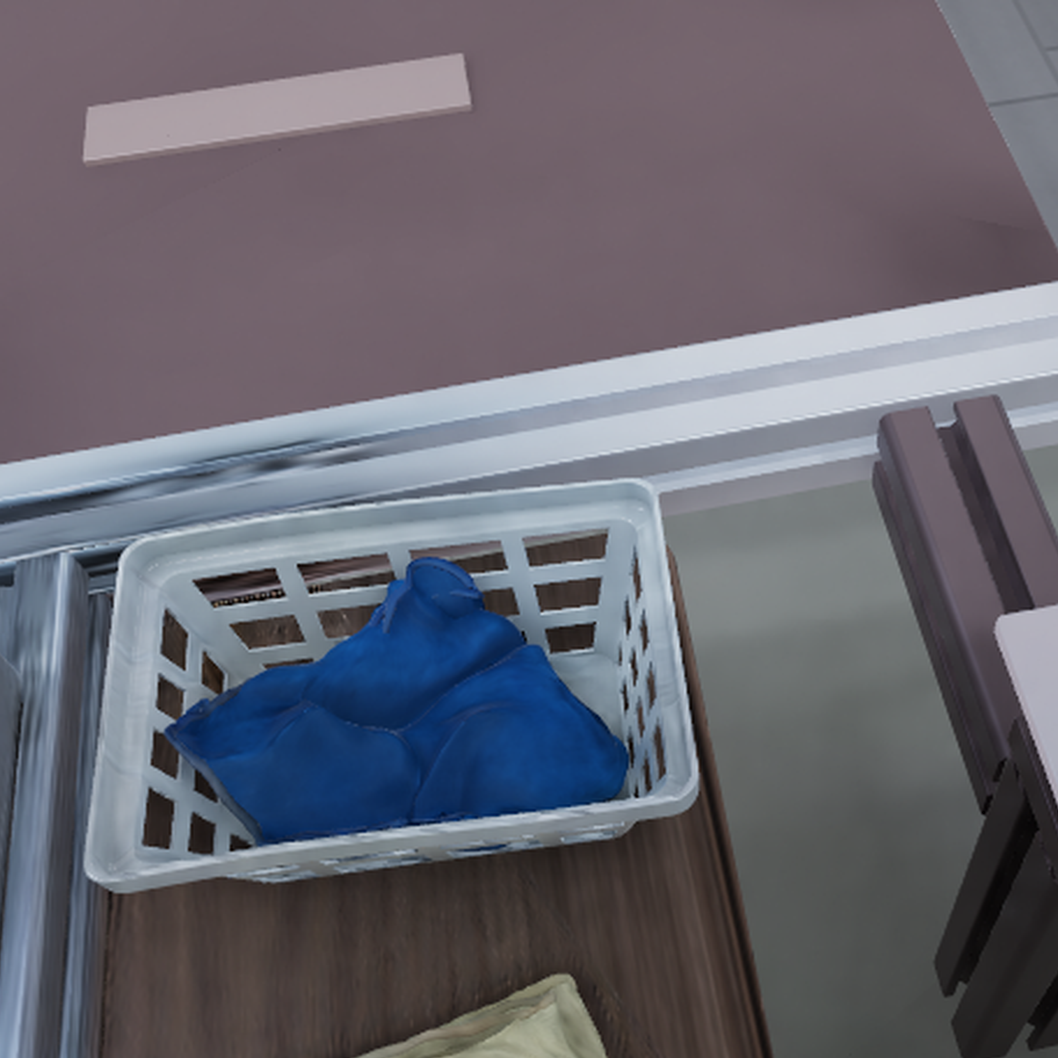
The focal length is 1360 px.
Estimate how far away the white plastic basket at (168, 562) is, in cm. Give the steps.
Actual size ≈ 14.9 cm
Edge pixels: (99, 722), (679, 645)
Size in pixels = sqrt((679 - 99)^2 + (722 - 645)^2) = 585 px
Distance = focal length * actual size / size in pixels = 1360 * 14.9 / 585 = 34.6 cm
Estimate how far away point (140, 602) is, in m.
0.37
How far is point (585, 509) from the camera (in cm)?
38.4
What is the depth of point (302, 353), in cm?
67.0
